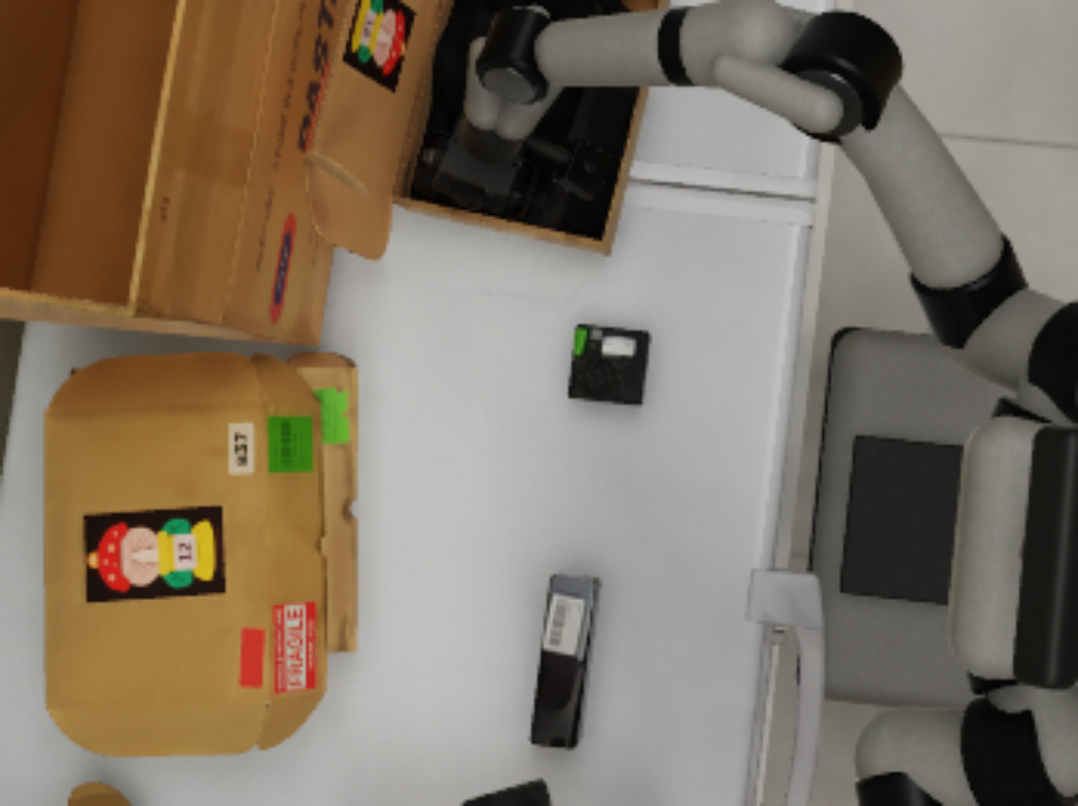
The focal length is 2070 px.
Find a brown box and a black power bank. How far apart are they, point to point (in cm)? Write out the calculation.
Brown box: at (223, 535), depth ≈ 182.7 cm
Black power bank: at (551, 724), depth ≈ 188.4 cm
Gap across the image ≈ 33.6 cm
Depth gap = 188.4 - 182.7 = 5.7 cm
Total distance = √(gap across the image² + depth gap²) = √(33.6² + 5.7²) = 34.1 cm
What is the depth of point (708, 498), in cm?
195.0
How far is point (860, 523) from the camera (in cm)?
260.9
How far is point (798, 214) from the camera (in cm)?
197.5
